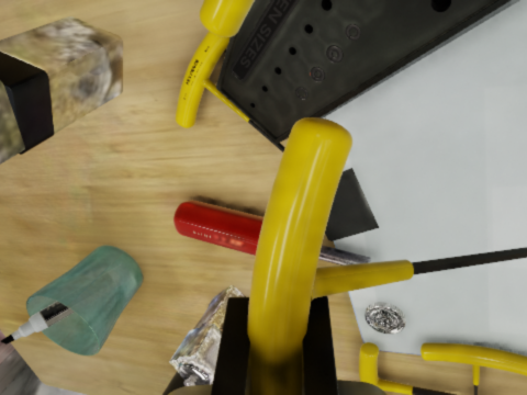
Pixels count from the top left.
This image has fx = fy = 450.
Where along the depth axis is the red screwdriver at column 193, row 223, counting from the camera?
About 13.6 inches
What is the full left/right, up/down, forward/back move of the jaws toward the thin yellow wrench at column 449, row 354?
Right by 4.9 inches, down by 7.1 inches, forward by 5.7 inches
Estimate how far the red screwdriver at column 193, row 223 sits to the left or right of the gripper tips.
Left by 2.7 inches
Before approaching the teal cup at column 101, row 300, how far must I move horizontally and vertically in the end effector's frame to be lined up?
Left by 6.3 inches, down by 7.2 inches
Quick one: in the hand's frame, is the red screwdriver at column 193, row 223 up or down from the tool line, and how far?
Down by 3.8 inches
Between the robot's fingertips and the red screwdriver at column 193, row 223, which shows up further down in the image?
The robot's fingertips
